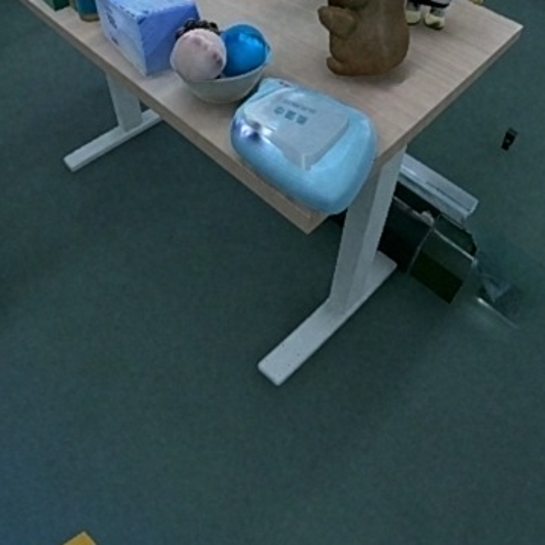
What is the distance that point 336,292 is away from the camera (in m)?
1.137

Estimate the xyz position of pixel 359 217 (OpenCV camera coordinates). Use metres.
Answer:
(0.170, -0.106, 0.872)

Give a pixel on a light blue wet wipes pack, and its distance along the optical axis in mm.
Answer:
(315, 164), 394 mm

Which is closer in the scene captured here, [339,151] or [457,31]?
[339,151]

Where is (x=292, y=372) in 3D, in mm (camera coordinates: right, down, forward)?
(48, 255, 1130)

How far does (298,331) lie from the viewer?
3.843ft

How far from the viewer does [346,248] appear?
974 millimetres

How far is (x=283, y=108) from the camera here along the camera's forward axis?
431 millimetres

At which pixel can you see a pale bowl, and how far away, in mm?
(225, 90), 471 mm

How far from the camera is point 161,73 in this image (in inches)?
21.50

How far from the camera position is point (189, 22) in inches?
18.25

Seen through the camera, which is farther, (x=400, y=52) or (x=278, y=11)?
(x=278, y=11)

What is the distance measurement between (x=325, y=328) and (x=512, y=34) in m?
0.827

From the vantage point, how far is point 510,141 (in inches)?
61.01

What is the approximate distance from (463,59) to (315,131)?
0.348 meters

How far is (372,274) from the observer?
1265 millimetres

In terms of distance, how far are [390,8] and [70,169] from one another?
54.90 inches

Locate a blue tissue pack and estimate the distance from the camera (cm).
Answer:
(123,3), 49.2 cm

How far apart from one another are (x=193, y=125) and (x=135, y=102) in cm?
122.0

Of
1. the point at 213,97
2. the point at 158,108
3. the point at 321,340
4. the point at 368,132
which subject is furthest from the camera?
the point at 321,340
